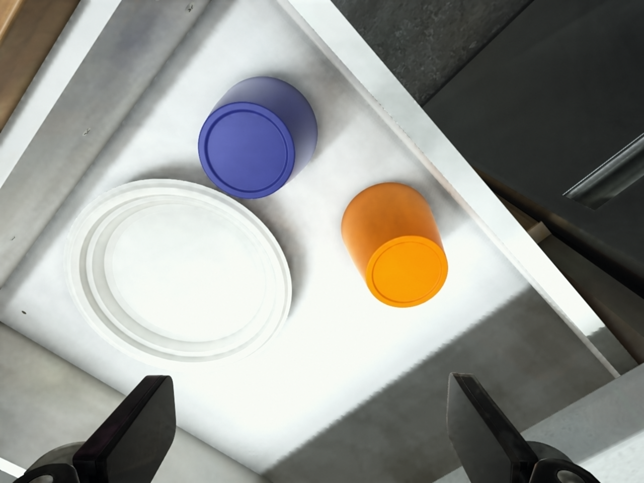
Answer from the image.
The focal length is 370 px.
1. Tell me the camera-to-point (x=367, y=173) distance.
11 inches
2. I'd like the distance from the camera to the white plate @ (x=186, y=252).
12 inches
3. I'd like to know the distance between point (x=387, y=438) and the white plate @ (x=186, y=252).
12 inches
